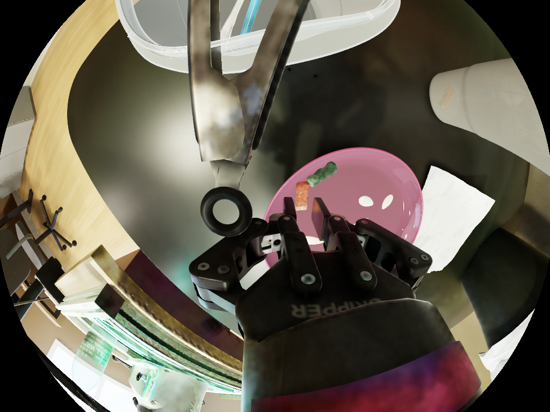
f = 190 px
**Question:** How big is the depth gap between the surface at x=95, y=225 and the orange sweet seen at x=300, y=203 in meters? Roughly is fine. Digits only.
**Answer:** 0.86

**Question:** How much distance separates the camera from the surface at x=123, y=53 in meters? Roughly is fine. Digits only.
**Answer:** 0.11

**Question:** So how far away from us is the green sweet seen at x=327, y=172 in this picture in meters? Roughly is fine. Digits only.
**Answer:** 0.16

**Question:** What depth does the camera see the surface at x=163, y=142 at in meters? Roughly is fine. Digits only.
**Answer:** 0.16

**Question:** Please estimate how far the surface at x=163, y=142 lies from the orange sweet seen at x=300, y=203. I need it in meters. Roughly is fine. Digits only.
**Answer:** 0.15

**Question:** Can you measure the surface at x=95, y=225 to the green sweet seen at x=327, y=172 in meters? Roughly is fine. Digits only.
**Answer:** 1.69

